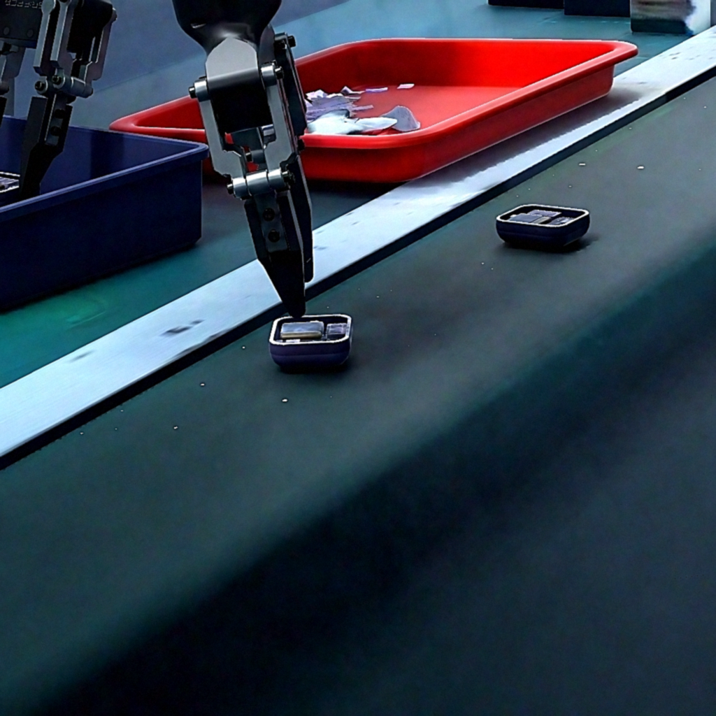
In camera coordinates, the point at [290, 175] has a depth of 1.08 metres.
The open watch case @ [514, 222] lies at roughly 1.30 metres from the camera.
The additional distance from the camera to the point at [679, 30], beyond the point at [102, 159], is 0.46 metres.
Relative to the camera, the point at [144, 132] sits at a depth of 1.50 metres.
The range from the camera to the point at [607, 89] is 1.62 metres.
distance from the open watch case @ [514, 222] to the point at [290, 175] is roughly 0.25 metres
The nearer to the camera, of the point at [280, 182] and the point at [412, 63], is the point at [280, 182].
